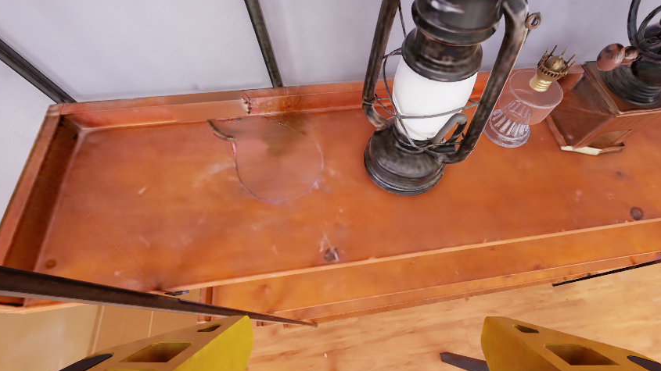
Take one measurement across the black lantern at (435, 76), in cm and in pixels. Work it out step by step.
Real size ≈ 13.0 cm
Opposite edges: (368, 62), (502, 91)
Size in the image = √((502 − 368)² + (91 − 62)²) = 137 px
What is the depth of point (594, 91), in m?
0.339
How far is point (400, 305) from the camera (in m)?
1.439
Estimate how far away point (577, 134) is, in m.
0.370
